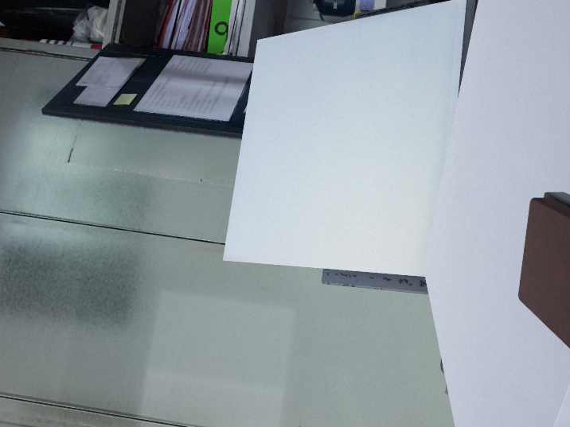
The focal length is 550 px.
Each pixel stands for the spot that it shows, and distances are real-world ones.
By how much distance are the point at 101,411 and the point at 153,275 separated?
0.34m

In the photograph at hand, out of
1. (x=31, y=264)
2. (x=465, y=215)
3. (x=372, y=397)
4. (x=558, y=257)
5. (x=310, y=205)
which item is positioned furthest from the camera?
(x=31, y=264)

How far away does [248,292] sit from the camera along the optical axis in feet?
4.32

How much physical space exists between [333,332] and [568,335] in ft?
4.07

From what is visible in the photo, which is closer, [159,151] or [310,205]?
[310,205]

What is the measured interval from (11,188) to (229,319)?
641mm

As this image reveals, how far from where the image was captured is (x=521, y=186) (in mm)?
189

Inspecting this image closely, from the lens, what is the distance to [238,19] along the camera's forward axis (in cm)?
148.4

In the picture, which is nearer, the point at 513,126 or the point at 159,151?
the point at 513,126

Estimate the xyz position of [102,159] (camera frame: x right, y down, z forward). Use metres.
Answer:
(-0.460, -0.136, 1.385)

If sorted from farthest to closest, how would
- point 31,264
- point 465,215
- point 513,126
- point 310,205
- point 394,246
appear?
point 31,264 > point 310,205 > point 394,246 > point 465,215 > point 513,126

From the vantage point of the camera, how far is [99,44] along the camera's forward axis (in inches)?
59.69

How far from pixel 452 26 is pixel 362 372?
1.00m

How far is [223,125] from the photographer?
3.853 ft

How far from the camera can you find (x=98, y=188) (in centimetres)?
137.1

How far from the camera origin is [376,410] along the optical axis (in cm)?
125.9

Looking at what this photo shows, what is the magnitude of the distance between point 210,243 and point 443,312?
3.558 ft

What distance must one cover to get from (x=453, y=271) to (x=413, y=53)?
222mm

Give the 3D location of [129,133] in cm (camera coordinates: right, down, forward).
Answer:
(-39.4, -20.2, 139.4)

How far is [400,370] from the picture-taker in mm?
1271

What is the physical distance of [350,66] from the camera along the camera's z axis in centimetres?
46.5

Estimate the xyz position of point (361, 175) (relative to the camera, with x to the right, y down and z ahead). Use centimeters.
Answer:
(6.1, -3.0, 43.5)

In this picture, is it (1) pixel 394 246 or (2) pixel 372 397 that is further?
(2) pixel 372 397
